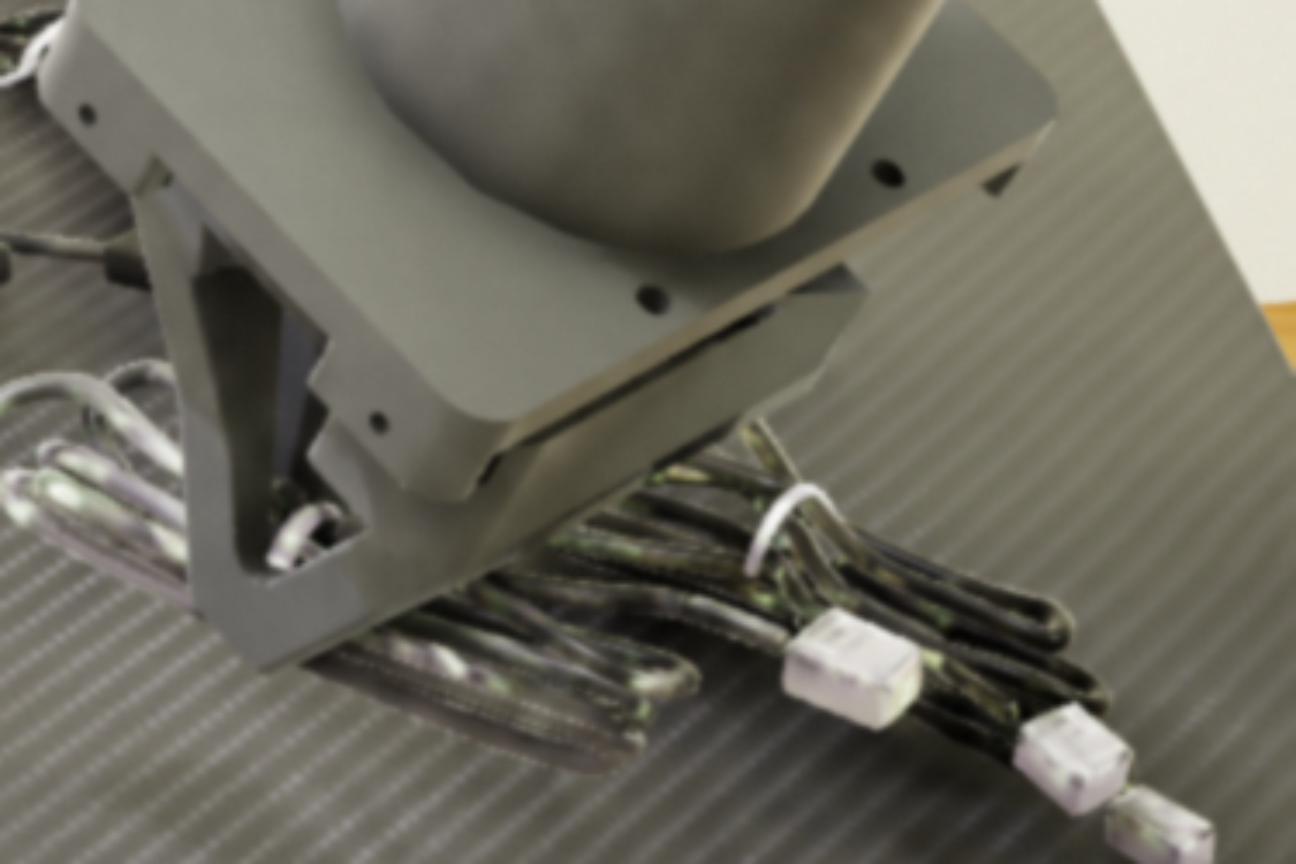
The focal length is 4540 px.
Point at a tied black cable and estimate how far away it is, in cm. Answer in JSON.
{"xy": [858, 682], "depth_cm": 50.0}
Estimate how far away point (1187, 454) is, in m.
0.69
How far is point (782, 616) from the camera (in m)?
0.63
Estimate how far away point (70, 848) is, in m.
0.60
